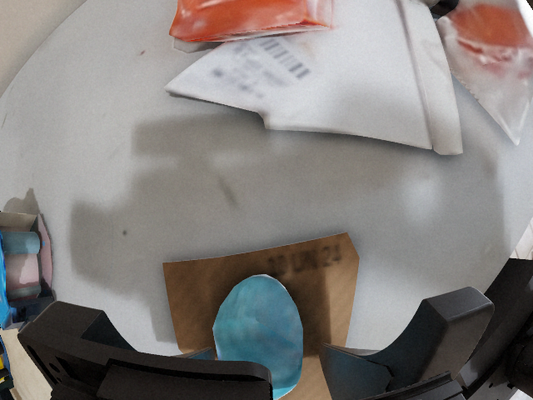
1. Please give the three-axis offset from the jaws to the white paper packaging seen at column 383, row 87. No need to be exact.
4 inches to the right, 7 inches up and 3 inches forward from the fingertips.
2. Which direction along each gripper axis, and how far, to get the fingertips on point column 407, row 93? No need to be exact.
In the tool frame, the offset from the fingertips to point column 407, row 93 is 4 inches to the right, 7 inches up and 2 inches forward.
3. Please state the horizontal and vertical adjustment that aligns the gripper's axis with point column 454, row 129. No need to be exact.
The alignment correction needed for point column 454, row 129 in the tool frame is 6 inches to the right and 6 inches up.
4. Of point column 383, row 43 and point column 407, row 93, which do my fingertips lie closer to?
Pretty sure it's point column 407, row 93.
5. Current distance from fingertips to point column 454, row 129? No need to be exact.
roughly 8 inches
